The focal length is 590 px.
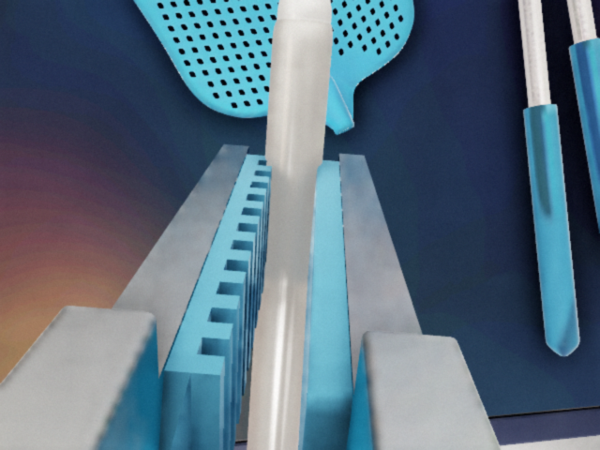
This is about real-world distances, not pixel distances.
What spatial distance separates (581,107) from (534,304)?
7.8cm

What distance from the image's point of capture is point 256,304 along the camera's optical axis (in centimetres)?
7.0

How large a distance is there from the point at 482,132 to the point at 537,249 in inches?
1.96

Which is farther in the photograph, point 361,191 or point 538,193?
point 538,193

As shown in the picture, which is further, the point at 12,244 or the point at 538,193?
the point at 538,193

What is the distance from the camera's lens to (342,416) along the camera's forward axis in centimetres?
3.9

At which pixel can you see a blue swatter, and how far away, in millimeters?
(555, 328), 220 millimeters

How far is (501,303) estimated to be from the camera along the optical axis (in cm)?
22.8

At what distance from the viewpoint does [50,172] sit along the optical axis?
20.3 centimetres

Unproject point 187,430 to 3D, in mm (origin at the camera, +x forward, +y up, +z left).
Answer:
(42, -15, 8)

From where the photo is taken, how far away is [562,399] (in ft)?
0.76

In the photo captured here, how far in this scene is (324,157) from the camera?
0.22 m

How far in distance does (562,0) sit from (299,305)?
211 mm

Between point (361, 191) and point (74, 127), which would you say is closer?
point (361, 191)

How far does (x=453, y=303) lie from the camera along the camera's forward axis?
0.737ft

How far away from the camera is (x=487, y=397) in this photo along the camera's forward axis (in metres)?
0.23

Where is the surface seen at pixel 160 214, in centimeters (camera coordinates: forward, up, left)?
(20.8, 0.4, 4.9)
